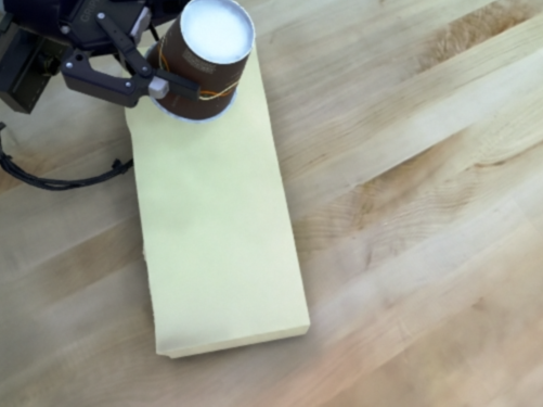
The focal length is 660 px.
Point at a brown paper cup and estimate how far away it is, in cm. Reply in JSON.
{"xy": [203, 28], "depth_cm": 52.4}
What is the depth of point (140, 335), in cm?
61.5
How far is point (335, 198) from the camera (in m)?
0.696
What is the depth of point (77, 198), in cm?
65.5
